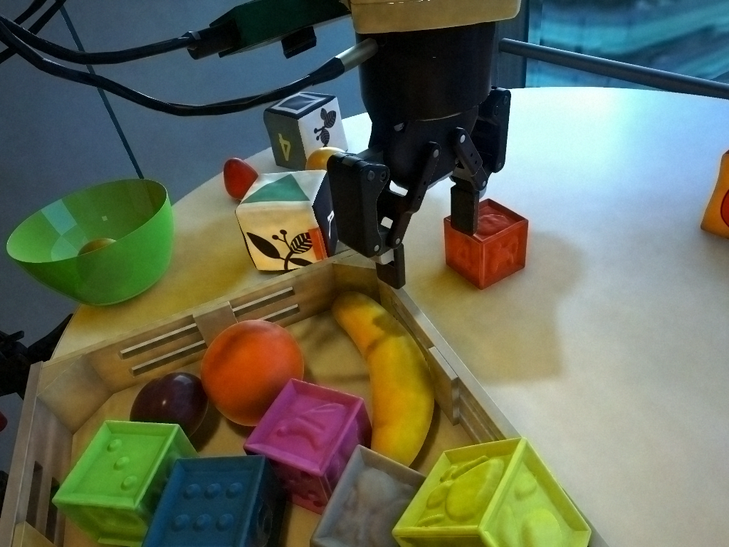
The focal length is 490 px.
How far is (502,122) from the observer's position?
33.4 centimetres

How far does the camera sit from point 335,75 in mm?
229

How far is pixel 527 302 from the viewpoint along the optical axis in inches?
16.69

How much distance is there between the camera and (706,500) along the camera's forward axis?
10.99 inches

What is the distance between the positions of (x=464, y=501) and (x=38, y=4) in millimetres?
438

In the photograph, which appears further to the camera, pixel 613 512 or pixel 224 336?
pixel 224 336

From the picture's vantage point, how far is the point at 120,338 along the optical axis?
38.0 cm

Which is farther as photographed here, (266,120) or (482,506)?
(266,120)

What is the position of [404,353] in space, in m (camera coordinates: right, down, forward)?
(0.027, 0.055, 0.334)

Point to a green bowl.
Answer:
[129,217]

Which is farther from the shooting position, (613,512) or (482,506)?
(613,512)

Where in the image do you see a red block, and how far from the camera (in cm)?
[504,228], 42.9 cm

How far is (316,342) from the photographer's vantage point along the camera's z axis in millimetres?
414

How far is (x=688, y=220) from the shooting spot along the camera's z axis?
481 mm

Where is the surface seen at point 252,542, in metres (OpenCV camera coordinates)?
(-0.060, 0.143, 0.259)

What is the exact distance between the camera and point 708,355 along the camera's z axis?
14.00 inches

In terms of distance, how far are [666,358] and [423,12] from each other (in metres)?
0.31

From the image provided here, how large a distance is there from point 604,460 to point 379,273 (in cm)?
18.6

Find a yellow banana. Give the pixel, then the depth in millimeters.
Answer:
(391, 360), 332 millimeters

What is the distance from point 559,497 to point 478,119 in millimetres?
238
